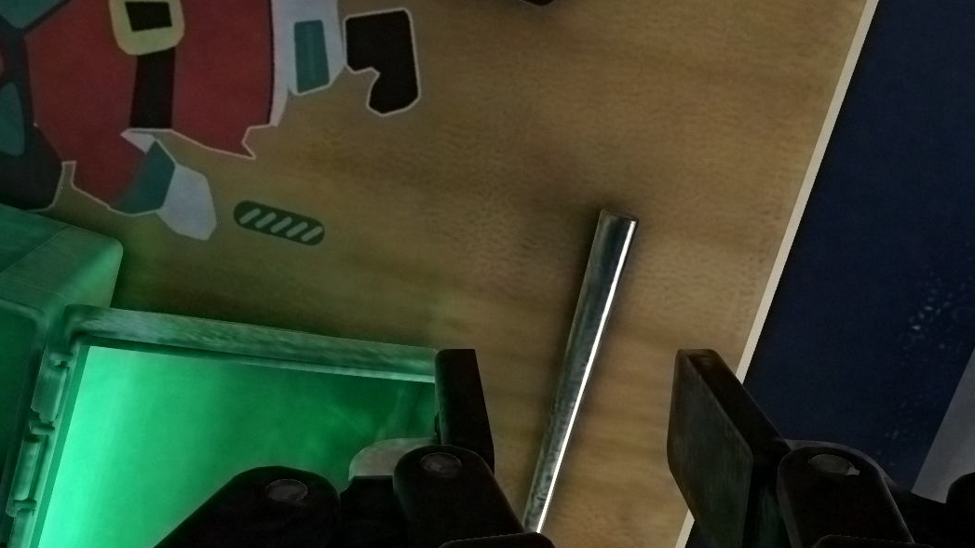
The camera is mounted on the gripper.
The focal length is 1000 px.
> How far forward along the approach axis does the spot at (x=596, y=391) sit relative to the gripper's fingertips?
That'd be 0.06 metres.
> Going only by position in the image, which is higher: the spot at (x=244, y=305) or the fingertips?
In the image, the spot at (x=244, y=305) appears higher than the fingertips.
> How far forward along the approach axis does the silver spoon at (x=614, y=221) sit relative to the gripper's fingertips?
That'd be 0.05 metres.
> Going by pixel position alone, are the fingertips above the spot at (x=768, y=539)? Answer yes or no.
Yes.
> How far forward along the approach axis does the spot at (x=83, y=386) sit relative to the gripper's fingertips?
That'd be 0.03 metres.
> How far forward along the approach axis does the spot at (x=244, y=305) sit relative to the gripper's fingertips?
That'd be 0.06 metres.
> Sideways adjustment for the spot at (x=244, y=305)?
Around 0.06 metres left.
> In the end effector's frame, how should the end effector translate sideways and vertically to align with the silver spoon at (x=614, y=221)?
You'd move 0.02 metres right and 0.02 metres up.
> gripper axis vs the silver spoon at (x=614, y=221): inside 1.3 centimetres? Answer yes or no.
No.
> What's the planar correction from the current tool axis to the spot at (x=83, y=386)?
It's 0.09 metres left and 0.01 metres down in the gripper's frame.
